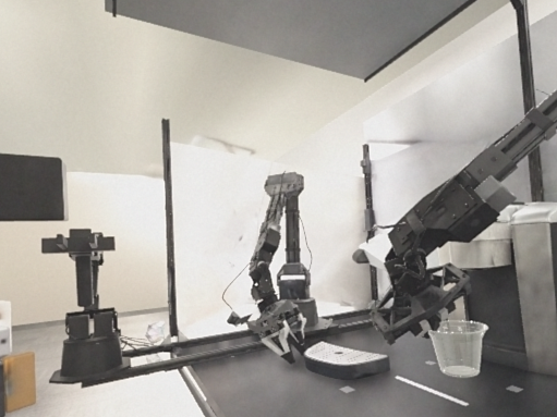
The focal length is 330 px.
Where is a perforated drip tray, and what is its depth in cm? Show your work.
Pixel: (328, 371)
Edge pixels: (305, 363), (388, 370)
Apparent span = sqrt((388 - 305)^2 + (370 - 363)^2) = 83 px
Physical span ≈ 16.9 cm
Distance = focal length * physical span / apparent span = 330 * 16.9 / 83 = 67.2 cm
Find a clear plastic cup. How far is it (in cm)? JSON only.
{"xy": [461, 360], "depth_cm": 51.0}
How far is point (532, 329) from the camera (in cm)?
60.6
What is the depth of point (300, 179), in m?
0.96
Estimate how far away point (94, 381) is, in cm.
68.3
